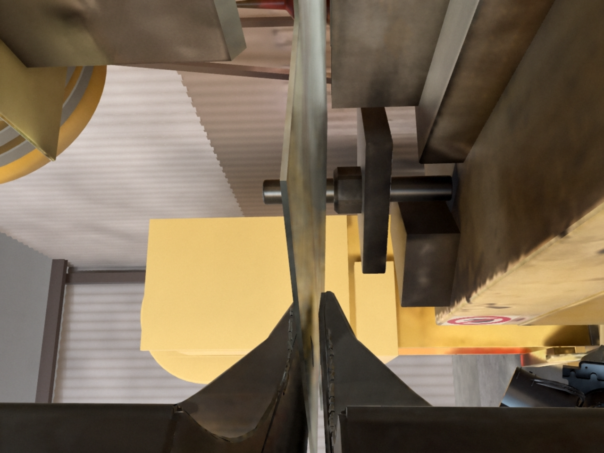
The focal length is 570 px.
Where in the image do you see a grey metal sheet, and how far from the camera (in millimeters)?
[311,74], 149 millimeters

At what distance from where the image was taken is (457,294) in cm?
32.4

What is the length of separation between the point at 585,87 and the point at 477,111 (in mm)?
90

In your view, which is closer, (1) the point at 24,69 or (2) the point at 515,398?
(1) the point at 24,69

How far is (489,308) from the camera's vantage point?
316 mm

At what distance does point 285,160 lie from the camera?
0.257ft

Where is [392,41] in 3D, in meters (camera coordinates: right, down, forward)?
(0.039, -0.080, 0.247)

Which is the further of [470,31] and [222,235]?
[222,235]

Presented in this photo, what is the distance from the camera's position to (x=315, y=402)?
16.2 cm

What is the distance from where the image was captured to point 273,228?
2014 mm

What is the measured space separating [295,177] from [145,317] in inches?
76.89

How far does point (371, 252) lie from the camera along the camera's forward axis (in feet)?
1.090

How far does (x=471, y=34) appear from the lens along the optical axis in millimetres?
196

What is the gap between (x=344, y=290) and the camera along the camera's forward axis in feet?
6.361

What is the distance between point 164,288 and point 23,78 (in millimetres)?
1730

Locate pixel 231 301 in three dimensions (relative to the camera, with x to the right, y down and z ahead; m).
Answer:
(-0.238, 0.255, 1.947)

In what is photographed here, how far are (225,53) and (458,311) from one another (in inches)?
7.51

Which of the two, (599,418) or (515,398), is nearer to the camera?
(599,418)
